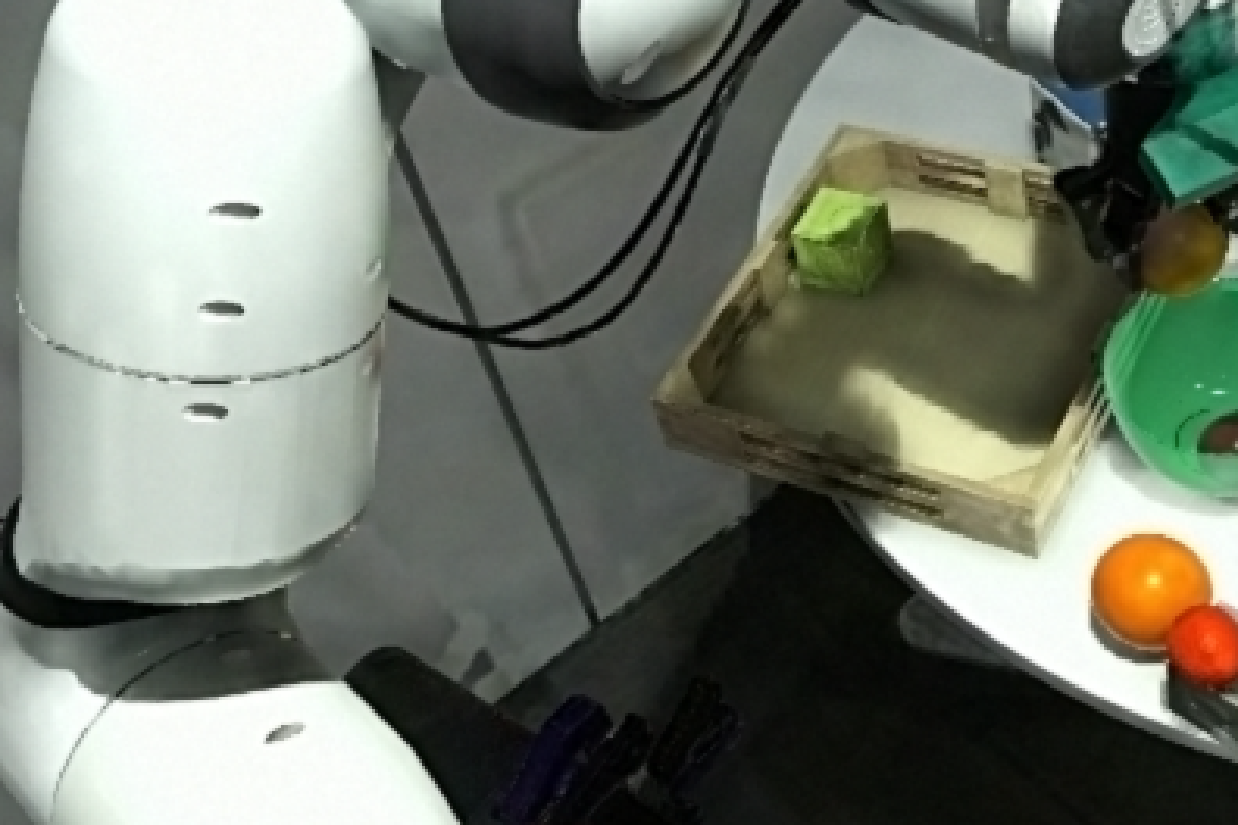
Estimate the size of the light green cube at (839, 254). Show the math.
Actual span ≈ 7.3 cm
Endpoints: (831, 290), (853, 194)
Span in pixels = √((853 − 831)² + (290 − 194)²) = 98 px
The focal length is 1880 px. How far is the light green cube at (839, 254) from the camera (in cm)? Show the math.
Depth = focal length × actual span / span in pixels = 1880 × 7.3 / 98 = 140.0 cm
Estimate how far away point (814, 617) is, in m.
2.11
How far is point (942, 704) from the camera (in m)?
2.01
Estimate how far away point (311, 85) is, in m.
0.53
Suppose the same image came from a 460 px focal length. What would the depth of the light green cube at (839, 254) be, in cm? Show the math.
Depth = focal length × actual span / span in pixels = 460 × 7.3 / 98 = 34.3 cm
